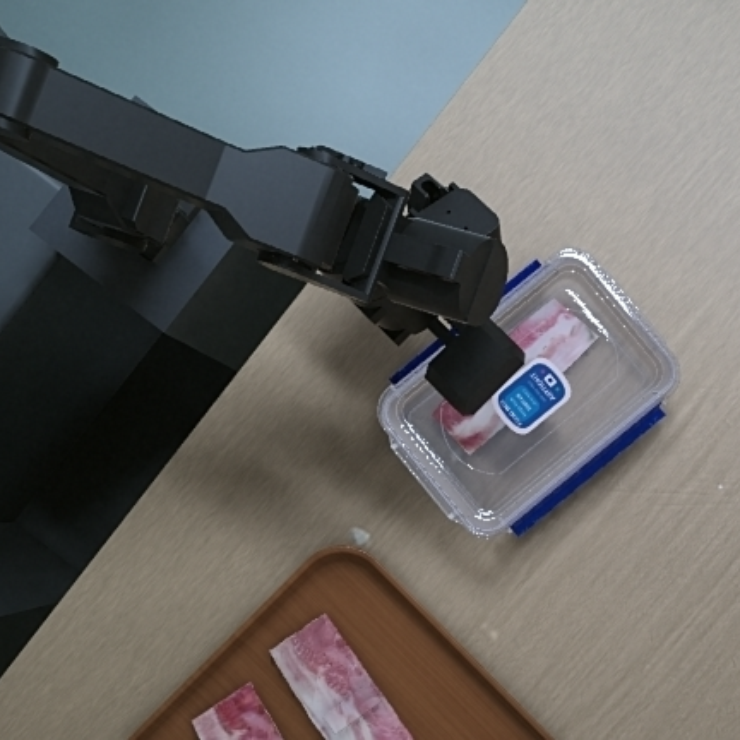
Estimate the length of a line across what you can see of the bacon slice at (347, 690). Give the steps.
Actual span ≈ 5.6 cm
Edge pixels: (309, 717), (368, 676)
Span in the image = sqrt((368 - 309)^2 + (717 - 676)^2) = 72 px
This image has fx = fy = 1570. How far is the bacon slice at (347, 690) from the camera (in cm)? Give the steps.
Distance from the camera = focal length * actual span / span in the image = 1570 * 5.6 / 72 = 122.1 cm
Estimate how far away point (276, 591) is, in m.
1.24
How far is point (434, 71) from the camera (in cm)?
204.7
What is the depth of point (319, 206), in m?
0.95
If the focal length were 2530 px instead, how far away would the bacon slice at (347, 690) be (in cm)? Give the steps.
Distance from the camera = focal length * actual span / span in the image = 2530 * 5.6 / 72 = 196.8 cm
